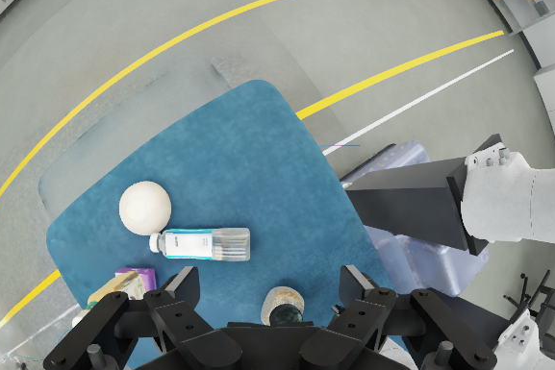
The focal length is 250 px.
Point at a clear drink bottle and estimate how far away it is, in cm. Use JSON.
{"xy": [227, 247], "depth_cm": 46.1}
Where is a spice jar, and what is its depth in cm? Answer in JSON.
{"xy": [284, 295], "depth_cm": 47.1}
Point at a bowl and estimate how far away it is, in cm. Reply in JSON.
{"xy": [152, 211], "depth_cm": 45.0}
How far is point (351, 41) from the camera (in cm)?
124.3
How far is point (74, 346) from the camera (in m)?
0.056
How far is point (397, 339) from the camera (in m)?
0.581
